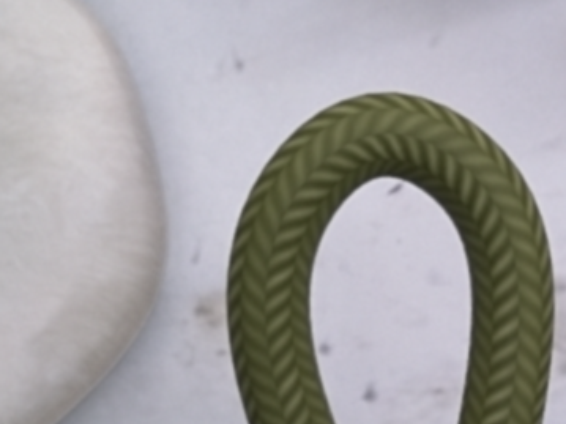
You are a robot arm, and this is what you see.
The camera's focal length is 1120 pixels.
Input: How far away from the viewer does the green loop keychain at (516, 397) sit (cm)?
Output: 9.7 cm
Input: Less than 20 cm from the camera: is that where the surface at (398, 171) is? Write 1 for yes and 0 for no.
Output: 1
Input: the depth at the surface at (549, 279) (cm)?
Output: 9.9 cm
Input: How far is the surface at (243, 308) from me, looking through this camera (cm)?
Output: 9.8 cm
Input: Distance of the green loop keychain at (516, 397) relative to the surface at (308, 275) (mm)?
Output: 21 mm
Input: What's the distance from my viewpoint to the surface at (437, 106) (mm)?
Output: 99 mm
